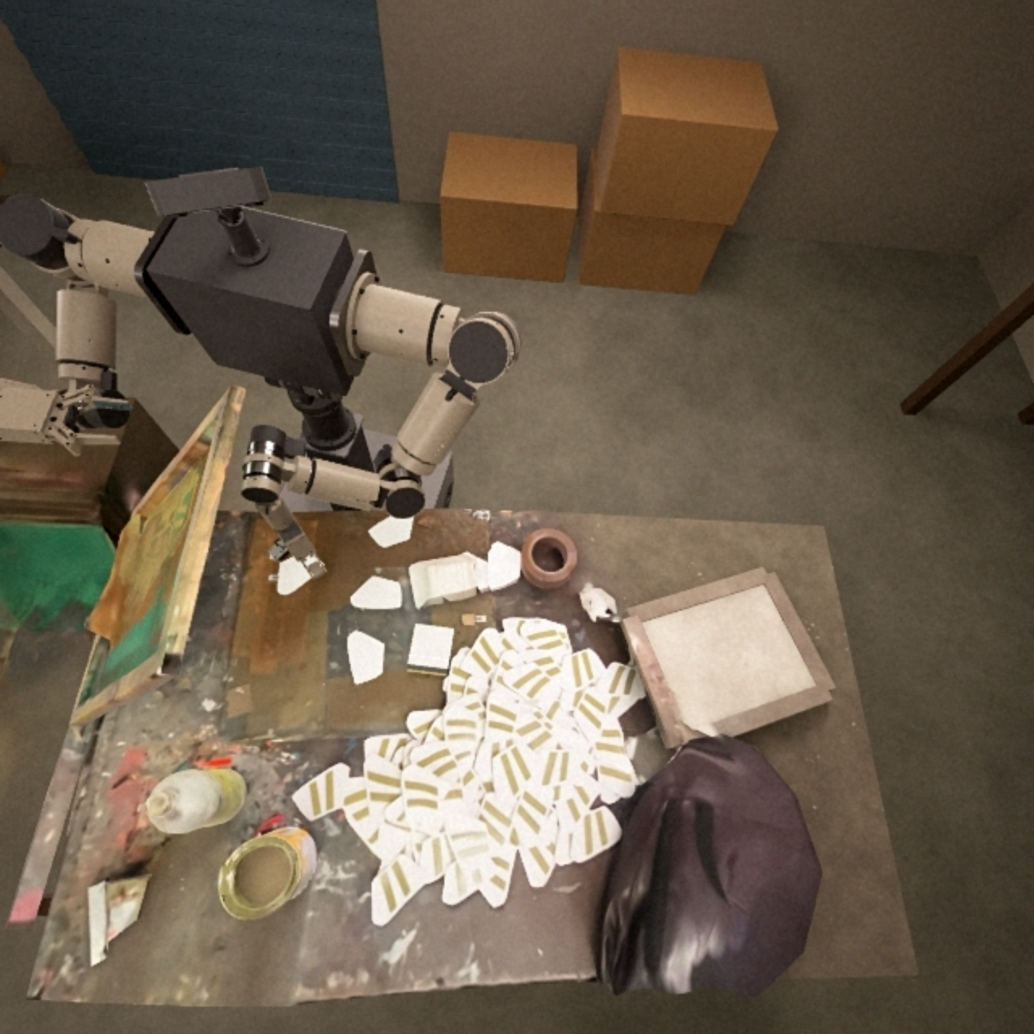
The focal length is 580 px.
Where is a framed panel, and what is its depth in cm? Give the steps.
Location: (705, 687)
Endpoints: (700, 586), (753, 730)
Apparent span = √((753 - 700)² + (730 - 586)²) = 153 px
Actual span ≈ 28.9 cm
Distance from the camera = focal length · actual span / apparent span = 580 · 28.9 / 153 = 109.6 cm
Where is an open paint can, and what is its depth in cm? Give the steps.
Location: (270, 866)
Endpoints: (245, 842), (288, 900)
Apparent span = √((288 - 245)² + (900 - 842)²) = 72 px
Actual span ≈ 10.7 cm
Distance from the camera = focal length · actual span / apparent span = 580 · 10.7 / 72 = 86.2 cm
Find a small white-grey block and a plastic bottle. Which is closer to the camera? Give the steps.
Small white-grey block: pixel (430, 637), depth ≈ 115.9 cm
Plastic bottle: pixel (209, 792), depth ≈ 87.8 cm
Compare the depths: 87.8 < 115.9
Closer: plastic bottle
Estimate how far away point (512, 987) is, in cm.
159.6
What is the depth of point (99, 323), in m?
1.141
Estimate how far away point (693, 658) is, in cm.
114.4
